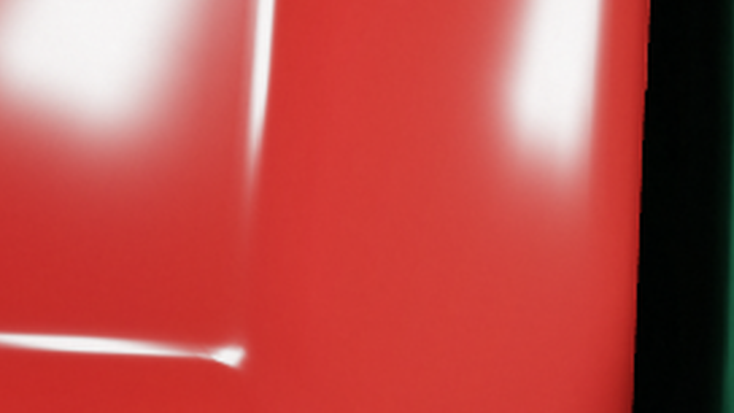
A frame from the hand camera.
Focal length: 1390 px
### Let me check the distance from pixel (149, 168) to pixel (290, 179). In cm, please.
1.9 centimeters

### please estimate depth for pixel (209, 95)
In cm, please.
18.7 centimeters

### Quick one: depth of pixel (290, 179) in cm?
18.3 centimeters

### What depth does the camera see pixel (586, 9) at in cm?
17.0 centimeters

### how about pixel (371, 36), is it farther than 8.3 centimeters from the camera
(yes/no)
yes

